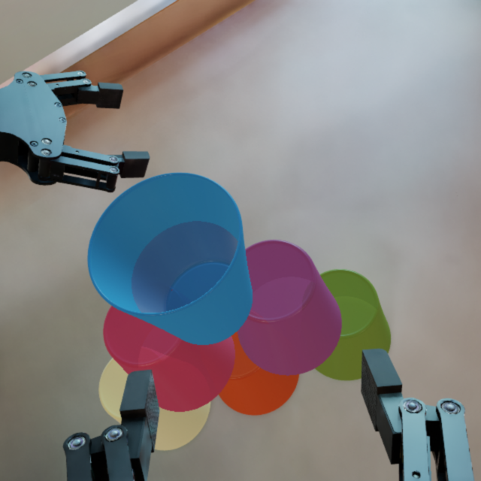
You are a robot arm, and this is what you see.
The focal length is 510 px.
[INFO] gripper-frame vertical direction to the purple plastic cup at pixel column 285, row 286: Down
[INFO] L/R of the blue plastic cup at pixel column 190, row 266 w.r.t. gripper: Left
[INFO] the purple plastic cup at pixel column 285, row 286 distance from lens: 31 cm
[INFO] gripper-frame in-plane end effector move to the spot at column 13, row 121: Left 14 cm, up 5 cm
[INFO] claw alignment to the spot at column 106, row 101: Left 10 cm, up 5 cm
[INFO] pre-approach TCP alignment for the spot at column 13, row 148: Left 14 cm, up 3 cm
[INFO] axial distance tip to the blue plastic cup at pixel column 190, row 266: 11 cm
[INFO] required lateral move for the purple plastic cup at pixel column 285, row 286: Right
